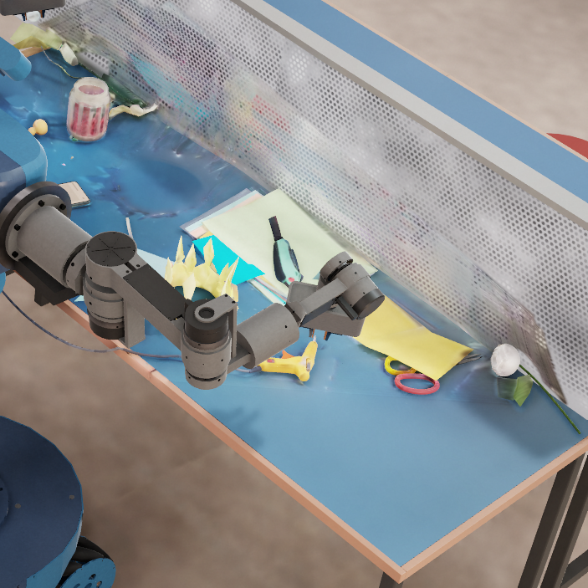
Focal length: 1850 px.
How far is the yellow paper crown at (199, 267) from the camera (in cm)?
351.2
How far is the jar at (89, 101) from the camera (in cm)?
392.8
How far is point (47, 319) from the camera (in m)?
4.656
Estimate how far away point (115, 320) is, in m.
3.016
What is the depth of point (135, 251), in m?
2.957
